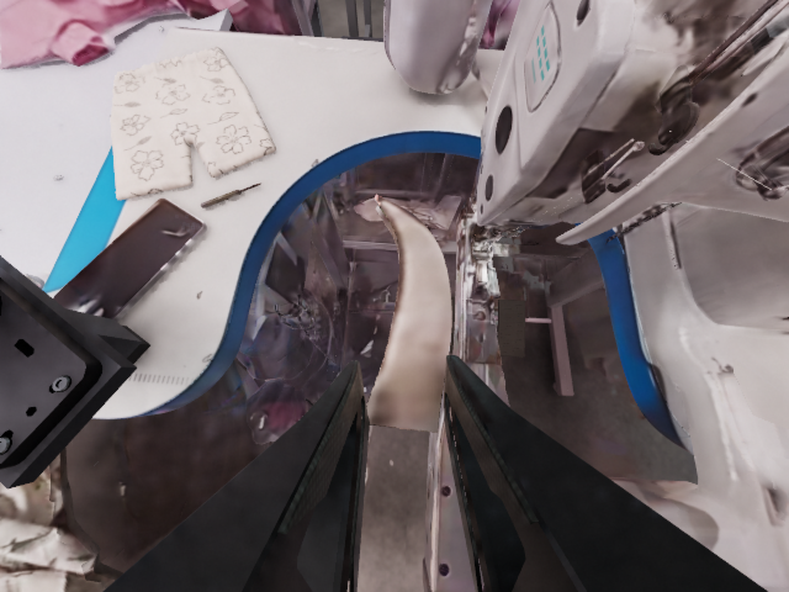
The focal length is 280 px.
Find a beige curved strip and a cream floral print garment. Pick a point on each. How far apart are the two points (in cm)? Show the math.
Beige curved strip: at (396, 401), depth ≈ 9.8 cm
Cream floral print garment: at (211, 102), depth ≈ 38.9 cm
Difference in the image plane ≈ 40.5 cm
Depth difference = 38.9 − 9.8 = 29.1 cm
Straight-line distance = √(difference in the image plane² + depth difference²) = √(40.5² + 29.1²) = 49.9 cm
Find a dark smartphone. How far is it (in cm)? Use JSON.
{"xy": [131, 249], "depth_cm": 31.8}
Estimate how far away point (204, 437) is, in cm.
62.9
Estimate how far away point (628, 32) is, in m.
0.081
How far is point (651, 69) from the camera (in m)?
0.085
